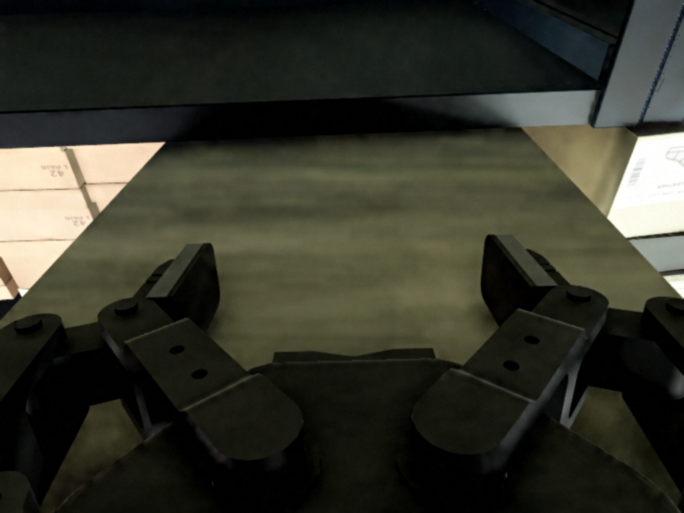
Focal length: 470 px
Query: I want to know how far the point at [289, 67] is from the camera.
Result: 0.358 meters
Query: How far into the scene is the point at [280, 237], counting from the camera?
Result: 0.194 meters
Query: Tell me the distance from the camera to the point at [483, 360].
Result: 0.076 meters
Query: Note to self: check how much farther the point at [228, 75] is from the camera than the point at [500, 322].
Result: 0.210 meters
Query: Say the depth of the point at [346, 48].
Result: 0.397 meters
